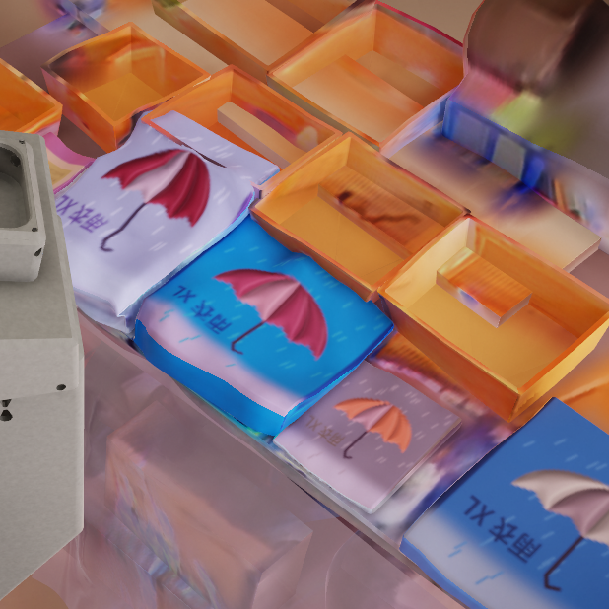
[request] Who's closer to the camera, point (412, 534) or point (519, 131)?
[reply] point (412, 534)
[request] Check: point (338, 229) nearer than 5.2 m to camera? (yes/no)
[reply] yes
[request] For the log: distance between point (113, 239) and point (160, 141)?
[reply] about 0.23 m
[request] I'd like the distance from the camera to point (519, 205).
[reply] about 2.58 m
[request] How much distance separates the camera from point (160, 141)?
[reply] about 2.46 m
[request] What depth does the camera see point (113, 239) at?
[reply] about 2.34 m
